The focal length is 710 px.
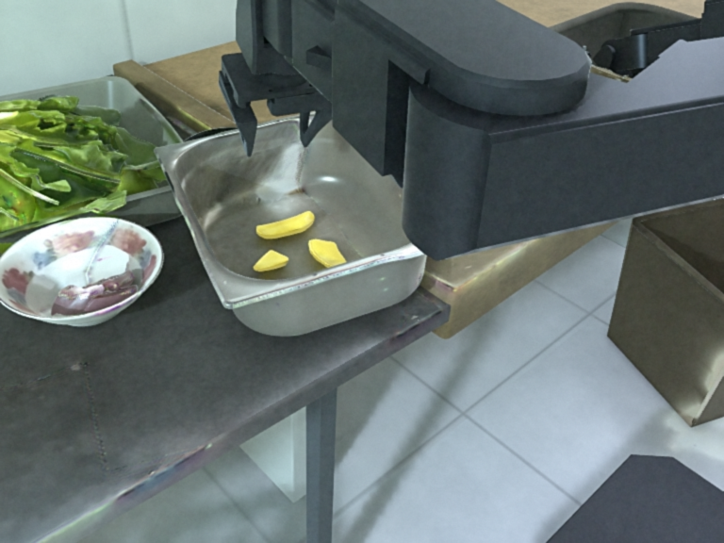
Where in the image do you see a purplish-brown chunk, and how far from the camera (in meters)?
[78,301], 0.751 meters

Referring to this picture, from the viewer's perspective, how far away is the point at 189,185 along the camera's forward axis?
0.882 metres

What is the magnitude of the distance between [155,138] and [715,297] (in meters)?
1.310

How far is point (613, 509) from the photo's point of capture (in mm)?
1384

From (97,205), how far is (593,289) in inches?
71.14

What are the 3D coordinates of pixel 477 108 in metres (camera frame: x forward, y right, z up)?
(0.344, 0.056, 0.078)

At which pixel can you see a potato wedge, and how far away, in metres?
(320, 250), 0.840 metres

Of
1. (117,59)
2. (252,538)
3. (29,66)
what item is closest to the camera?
(29,66)

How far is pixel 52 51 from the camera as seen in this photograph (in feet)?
3.940

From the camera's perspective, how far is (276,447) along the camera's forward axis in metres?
1.581

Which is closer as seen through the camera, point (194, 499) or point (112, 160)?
point (112, 160)

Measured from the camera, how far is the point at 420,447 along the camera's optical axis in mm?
1790

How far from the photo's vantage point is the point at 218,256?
863mm

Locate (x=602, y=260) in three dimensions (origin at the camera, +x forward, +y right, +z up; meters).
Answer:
(2.430, 0.819, 0.037)

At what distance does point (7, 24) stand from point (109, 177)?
17.82 inches

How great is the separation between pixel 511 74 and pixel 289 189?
0.653m

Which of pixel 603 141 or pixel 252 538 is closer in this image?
pixel 603 141

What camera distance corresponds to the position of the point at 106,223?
0.845 metres

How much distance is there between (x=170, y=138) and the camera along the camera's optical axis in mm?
997
